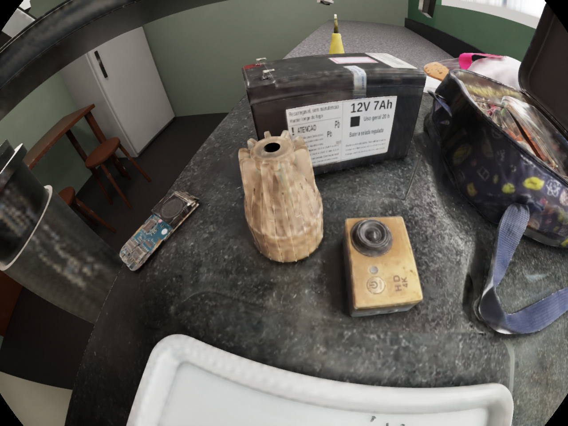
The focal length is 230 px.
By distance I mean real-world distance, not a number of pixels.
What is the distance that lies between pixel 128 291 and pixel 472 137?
332mm

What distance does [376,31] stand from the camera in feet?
2.791

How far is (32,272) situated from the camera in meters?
0.168

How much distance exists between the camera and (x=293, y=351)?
12.4 centimetres

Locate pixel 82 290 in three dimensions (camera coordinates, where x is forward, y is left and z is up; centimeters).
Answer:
(24.8, 31.0, -12.0)

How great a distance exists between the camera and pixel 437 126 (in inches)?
9.63

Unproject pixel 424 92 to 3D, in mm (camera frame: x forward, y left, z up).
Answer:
(330, -256, 219)

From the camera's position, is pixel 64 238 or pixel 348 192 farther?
pixel 64 238

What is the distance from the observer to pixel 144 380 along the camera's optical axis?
3.86 inches

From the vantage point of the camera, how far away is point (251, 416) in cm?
9.7

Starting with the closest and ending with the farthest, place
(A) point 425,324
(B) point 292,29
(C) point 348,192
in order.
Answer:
(A) point 425,324 < (C) point 348,192 < (B) point 292,29

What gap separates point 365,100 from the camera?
0.161 meters

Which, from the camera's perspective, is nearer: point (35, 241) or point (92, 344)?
point (92, 344)

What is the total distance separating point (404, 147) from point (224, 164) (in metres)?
0.192

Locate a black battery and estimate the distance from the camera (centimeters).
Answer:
(354, 131), 18.3 centimeters

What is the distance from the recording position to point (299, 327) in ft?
0.438

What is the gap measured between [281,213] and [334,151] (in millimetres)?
99

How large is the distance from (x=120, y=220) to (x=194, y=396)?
5.921 feet

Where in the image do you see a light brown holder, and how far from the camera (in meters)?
(270, 207), 0.124 meters

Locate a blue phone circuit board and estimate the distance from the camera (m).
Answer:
(132,256), 0.174 m
